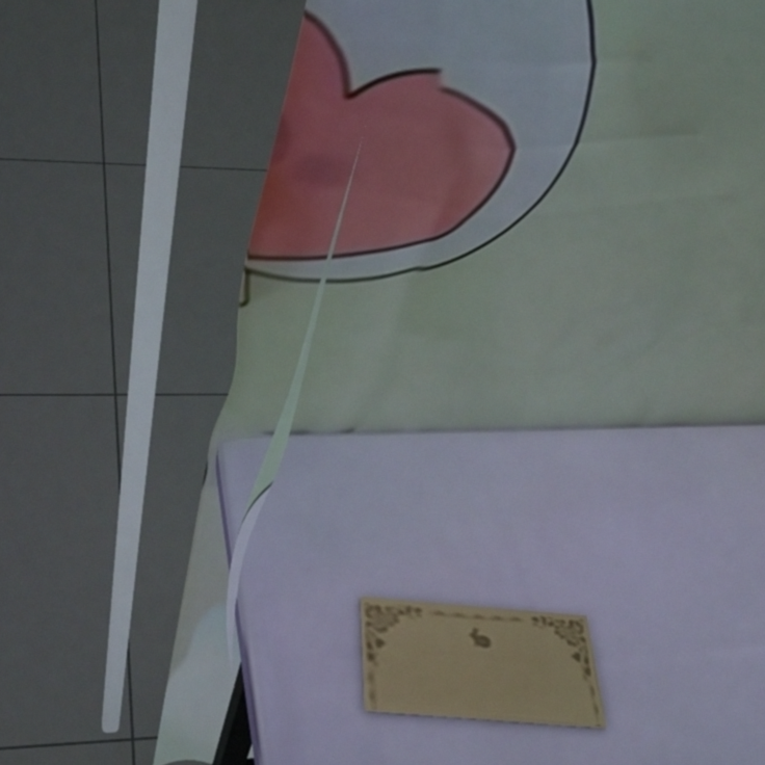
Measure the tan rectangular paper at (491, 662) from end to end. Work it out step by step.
Actual size: about 17.8 cm
Endpoints: (362, 653), (596, 670)
Size in the image = sqrt((596 - 362)^2 + (670 - 653)^2) = 235 px
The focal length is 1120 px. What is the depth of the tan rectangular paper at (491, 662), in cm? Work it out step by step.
Depth = focal length * actual size / size in the image = 1120 * 17.8 / 235 = 84.8 cm
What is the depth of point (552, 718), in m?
0.81
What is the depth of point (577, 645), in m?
0.85
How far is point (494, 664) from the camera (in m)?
0.83
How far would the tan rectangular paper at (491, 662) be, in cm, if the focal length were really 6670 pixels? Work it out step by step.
Depth = focal length * actual size / size in the image = 6670 * 17.8 / 235 = 505.2 cm
